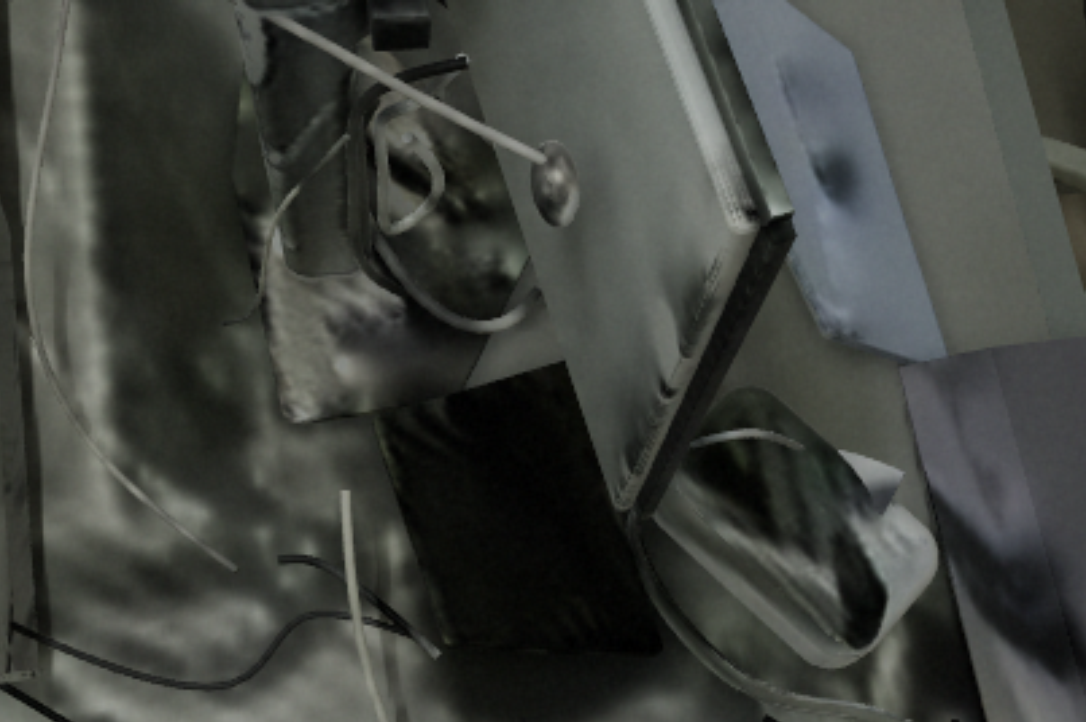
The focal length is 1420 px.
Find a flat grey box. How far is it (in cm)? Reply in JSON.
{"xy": [1028, 610], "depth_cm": 91.0}
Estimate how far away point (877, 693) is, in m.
0.93
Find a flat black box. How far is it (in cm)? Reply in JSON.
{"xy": [572, 585], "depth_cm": 89.3}
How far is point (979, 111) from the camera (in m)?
1.07
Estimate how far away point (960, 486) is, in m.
0.93
